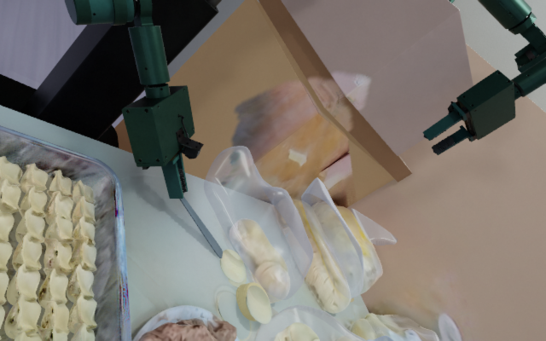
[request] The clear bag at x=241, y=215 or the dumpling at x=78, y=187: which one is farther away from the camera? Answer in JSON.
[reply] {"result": "clear bag"}
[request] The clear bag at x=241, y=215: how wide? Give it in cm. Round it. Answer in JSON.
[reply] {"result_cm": 16}
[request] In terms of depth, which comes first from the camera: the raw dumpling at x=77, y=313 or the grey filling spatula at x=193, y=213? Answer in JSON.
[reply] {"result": "raw dumpling"}
